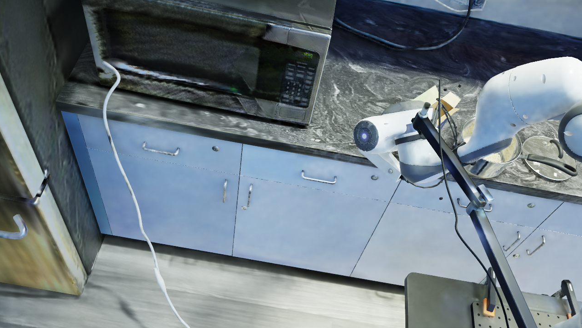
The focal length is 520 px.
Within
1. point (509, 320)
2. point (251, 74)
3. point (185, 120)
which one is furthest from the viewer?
point (185, 120)

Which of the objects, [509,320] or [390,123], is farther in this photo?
[509,320]

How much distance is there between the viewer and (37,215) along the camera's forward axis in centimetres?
150.8

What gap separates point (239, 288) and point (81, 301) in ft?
1.999

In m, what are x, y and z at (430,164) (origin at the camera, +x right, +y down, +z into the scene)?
(0.295, 0.000, 1.099)

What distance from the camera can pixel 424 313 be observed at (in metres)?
1.230

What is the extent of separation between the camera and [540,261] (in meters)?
1.836

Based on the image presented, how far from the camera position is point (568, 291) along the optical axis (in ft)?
4.197

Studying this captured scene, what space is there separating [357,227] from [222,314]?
666mm

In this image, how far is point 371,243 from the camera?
6.149 feet

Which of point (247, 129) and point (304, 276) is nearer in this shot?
point (247, 129)

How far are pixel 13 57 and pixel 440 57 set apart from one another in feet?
4.267

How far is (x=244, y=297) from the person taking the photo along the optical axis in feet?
6.868

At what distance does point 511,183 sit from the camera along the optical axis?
149.5cm

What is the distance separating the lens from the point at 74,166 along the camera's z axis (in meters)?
1.691

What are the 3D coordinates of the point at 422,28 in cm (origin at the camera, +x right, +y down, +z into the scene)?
(45.8, -47.4, 181.4)

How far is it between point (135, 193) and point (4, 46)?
75.0 centimetres
